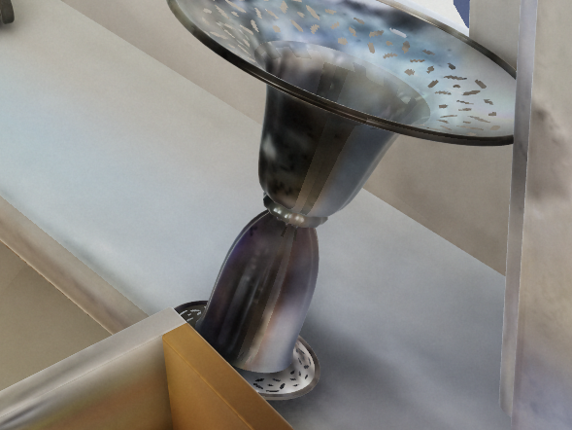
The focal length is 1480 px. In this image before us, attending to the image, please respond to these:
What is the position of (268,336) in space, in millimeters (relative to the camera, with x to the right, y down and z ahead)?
(-4, 30, 364)

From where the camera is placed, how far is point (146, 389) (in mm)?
320

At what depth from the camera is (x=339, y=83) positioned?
1.200 ft

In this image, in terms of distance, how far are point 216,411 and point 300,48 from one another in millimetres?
102

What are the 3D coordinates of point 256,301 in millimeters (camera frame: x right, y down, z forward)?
(-7, 21, 360)

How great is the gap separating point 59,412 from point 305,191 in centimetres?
8.0

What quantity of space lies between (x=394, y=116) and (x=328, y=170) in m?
0.03

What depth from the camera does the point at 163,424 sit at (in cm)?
32.9

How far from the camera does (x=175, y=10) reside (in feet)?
1.05

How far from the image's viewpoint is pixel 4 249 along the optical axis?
546 millimetres

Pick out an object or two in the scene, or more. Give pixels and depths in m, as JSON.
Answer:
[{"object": "dark goblet", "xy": [248, 307], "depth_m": 0.361}]

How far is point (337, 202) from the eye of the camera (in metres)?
0.35

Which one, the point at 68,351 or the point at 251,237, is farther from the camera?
the point at 68,351

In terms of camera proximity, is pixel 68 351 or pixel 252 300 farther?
pixel 68 351

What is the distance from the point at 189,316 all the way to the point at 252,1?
0.272ft

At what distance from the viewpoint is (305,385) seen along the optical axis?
14.69 inches

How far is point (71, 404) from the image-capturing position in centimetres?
30.8
